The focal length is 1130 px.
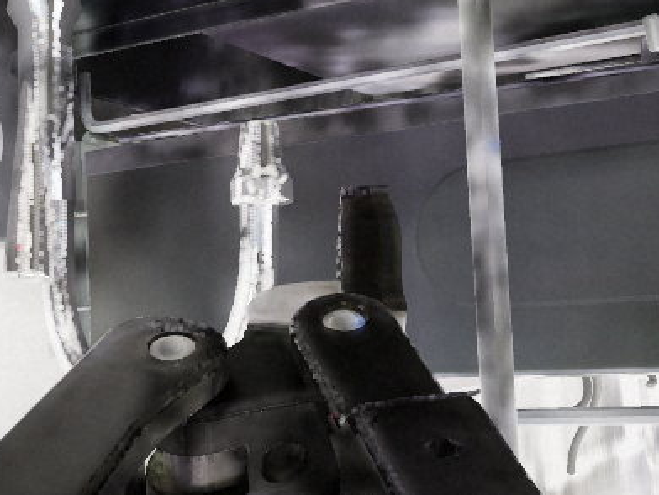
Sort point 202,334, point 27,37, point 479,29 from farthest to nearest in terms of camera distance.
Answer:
1. point 27,37
2. point 479,29
3. point 202,334

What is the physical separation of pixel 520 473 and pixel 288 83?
456mm

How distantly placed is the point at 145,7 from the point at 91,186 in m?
0.066

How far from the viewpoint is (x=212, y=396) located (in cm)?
11.6

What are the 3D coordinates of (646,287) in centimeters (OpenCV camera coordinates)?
(8.0, 1.0, 28.9)

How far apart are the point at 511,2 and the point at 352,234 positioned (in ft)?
1.060

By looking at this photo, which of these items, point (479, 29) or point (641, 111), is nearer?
point (479, 29)

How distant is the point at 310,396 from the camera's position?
0.121 metres

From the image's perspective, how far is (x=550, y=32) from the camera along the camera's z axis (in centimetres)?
49.9

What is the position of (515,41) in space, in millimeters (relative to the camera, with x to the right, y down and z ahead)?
(84, -93, 510)

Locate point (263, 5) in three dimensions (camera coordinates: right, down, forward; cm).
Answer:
(-1.9, -7.1, 32.8)

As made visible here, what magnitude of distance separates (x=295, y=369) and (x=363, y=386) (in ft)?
0.048

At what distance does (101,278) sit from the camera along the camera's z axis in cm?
37.7

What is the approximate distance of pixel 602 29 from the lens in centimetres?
29.8

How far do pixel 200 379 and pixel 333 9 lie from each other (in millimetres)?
350

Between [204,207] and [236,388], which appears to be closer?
[236,388]

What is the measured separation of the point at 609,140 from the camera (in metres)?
0.296

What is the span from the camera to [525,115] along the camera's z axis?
0.308 metres

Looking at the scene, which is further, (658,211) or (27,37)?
(27,37)

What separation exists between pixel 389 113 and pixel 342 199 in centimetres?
17.2

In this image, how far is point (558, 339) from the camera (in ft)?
0.985

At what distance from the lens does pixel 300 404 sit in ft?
0.393

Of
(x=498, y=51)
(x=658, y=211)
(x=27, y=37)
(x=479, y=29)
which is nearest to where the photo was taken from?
(x=479, y=29)
